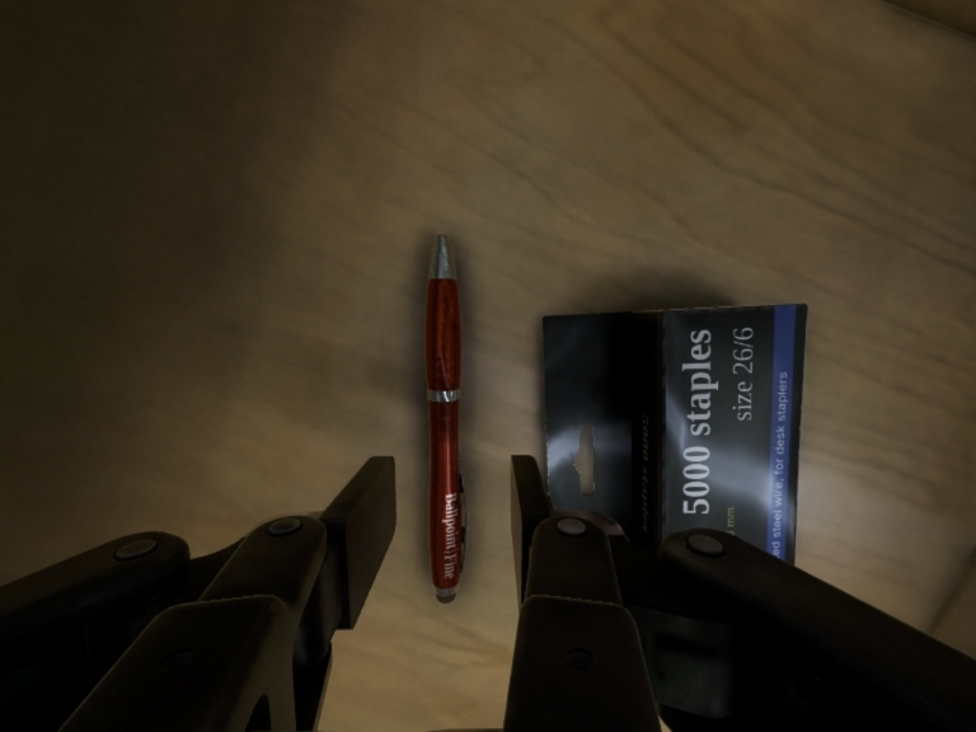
Aligning with the red pen at (441, 379). Lateral correction? Vertical correction? Reply in plain English. For the TCP to aim directly at the red pen at (441, 379), the required in-plane correction is 0.006 m left and 0.027 m up.
Estimate depth: the red pen at (441, 379). Reply in plain English. Measured from the camera, the red pen at (441, 379) is 0.139 m away.
TCP to the surface at (857, 512), side/vertical/depth components? Reply in plain English. For the jaws to reach the surface at (857, 512), they need to travel 0.147 m right, 0.025 m down and 0.038 m forward.
